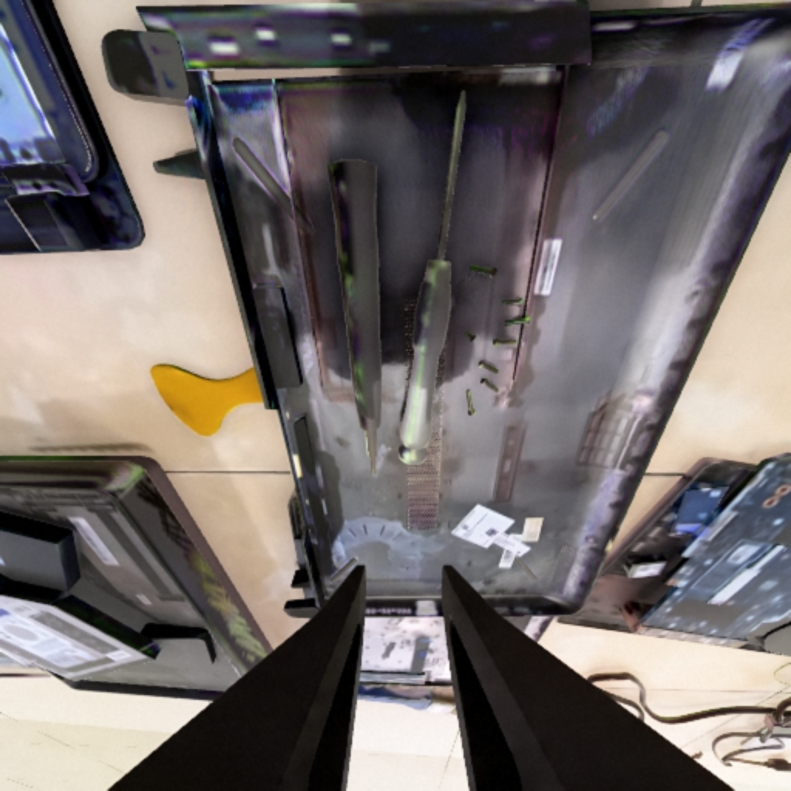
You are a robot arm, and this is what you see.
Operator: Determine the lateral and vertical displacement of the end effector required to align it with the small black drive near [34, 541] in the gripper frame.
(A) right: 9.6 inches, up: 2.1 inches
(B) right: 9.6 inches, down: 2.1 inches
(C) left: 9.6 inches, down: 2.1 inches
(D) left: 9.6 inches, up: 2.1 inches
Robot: C
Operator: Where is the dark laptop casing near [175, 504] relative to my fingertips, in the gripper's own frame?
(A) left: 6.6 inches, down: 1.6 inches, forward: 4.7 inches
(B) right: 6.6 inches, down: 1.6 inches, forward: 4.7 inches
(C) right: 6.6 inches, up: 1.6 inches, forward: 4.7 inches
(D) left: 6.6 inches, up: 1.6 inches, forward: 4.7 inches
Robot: A
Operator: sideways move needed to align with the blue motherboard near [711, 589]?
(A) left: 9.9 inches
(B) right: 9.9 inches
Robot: B
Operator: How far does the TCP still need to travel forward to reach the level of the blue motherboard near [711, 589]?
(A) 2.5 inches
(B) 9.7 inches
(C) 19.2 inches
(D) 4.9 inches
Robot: D
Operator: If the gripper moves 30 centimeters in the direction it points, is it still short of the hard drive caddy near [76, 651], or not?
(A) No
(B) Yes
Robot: A
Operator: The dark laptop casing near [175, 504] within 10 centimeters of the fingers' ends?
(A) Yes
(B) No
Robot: B
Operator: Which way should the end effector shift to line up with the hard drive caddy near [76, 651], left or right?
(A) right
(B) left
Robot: B
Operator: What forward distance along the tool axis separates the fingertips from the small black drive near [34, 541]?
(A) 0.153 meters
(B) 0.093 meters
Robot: B
